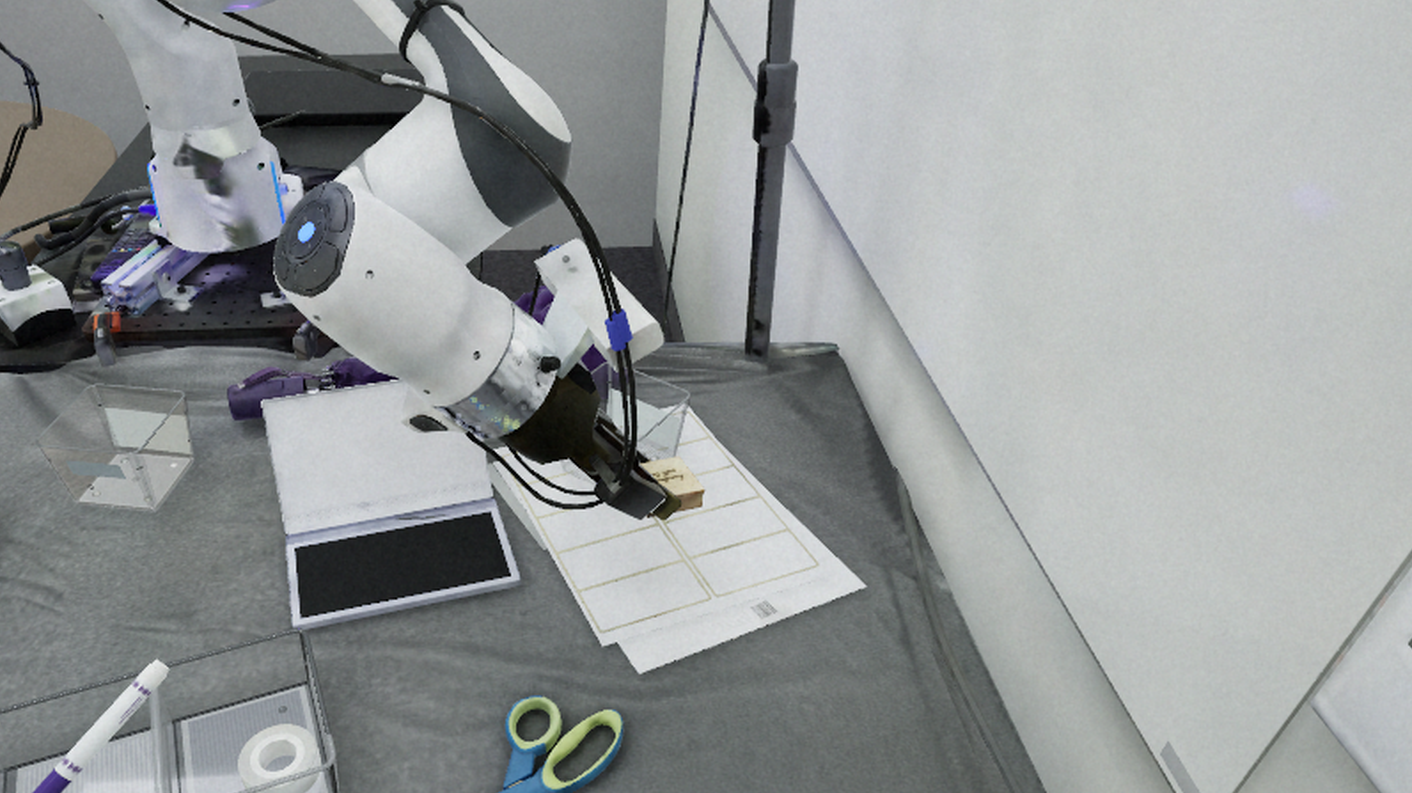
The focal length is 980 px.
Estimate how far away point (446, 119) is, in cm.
59.1
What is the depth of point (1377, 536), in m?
0.404
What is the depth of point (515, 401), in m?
0.633
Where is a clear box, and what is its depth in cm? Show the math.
Location: (155, 446)
Endpoints: (110, 509), (120, 385)
Size in the image = √((120 − 110)² + (509 − 385)²) = 124 px
True size ≈ 12.1 cm
Depth = focal length × true size / size in the image = 980 × 12.1 / 124 = 95.6 cm
